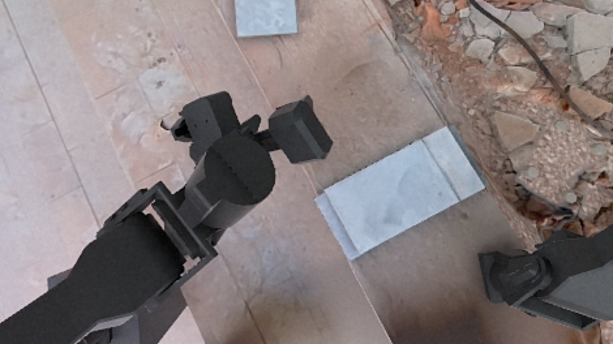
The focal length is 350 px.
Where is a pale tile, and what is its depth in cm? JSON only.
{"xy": [441, 162], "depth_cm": 49.2}
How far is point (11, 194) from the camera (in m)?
1.110
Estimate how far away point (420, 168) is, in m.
0.493
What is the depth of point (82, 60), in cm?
75.5
